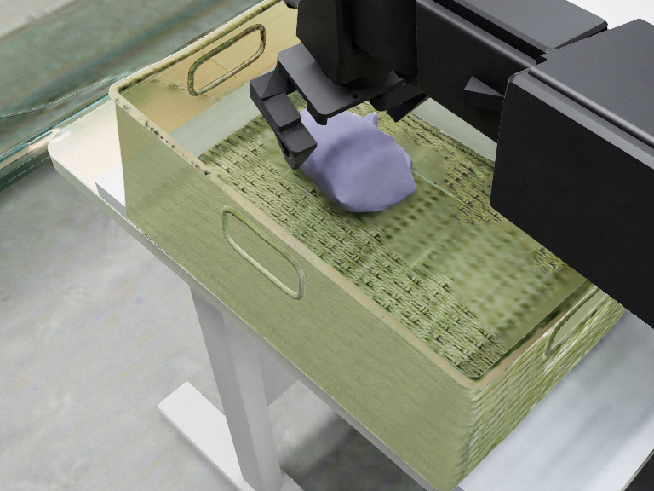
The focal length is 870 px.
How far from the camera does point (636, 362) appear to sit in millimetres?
638

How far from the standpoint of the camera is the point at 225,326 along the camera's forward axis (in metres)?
0.871

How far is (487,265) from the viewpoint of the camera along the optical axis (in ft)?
2.291

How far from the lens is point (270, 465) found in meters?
1.131

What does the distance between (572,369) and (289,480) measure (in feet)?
2.165

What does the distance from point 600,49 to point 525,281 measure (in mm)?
303

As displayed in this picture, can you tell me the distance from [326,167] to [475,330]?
0.177 m

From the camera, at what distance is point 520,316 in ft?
2.182

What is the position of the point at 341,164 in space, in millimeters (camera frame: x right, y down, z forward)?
(11, -65, 699)

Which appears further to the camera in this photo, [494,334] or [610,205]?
[494,334]

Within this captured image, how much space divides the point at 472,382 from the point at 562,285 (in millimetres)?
217

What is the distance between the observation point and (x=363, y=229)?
0.729m

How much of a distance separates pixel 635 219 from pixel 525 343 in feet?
0.541

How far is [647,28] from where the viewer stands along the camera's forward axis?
427 mm

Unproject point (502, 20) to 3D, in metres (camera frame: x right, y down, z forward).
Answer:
(0.091, -0.116, 0.444)

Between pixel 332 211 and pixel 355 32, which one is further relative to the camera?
pixel 332 211

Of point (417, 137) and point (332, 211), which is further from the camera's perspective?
point (417, 137)

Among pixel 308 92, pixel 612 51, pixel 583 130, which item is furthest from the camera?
pixel 308 92

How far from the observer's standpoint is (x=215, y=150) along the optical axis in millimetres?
796

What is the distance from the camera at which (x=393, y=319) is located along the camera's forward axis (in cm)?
52.5

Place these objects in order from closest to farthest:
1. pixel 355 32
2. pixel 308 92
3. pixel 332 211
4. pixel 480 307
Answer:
pixel 355 32 → pixel 308 92 → pixel 480 307 → pixel 332 211

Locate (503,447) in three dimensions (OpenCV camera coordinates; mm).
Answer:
(123, 140, 600)

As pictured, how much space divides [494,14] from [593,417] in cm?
30.9
